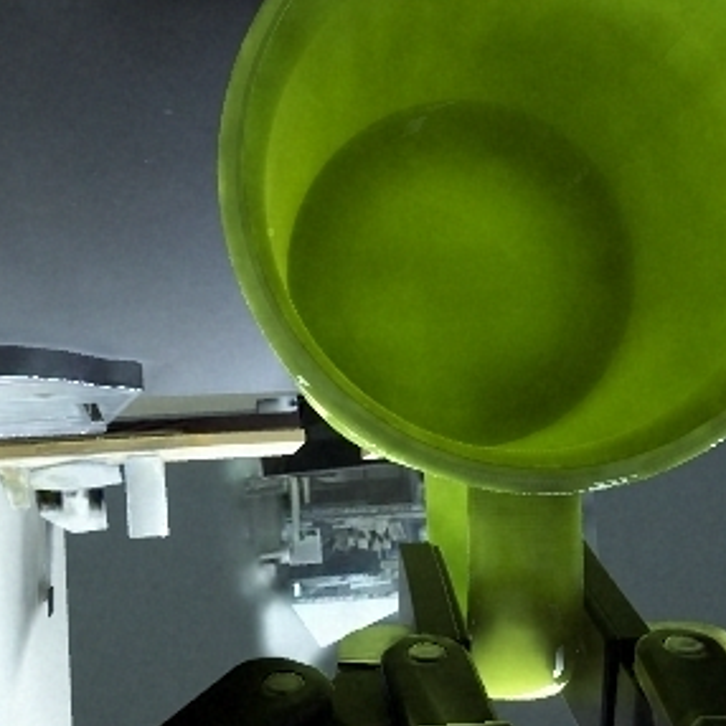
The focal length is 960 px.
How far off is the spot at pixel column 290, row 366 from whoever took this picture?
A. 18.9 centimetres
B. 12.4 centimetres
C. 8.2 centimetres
B.

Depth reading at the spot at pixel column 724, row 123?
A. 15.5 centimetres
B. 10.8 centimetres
A.

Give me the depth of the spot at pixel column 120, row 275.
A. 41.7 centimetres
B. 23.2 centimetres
A.

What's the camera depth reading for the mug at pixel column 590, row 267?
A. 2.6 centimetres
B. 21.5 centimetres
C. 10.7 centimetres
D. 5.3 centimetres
B.

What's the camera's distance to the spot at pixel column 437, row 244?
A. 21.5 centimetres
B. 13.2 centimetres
A.

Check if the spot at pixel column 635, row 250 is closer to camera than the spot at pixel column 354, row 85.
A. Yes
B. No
B.

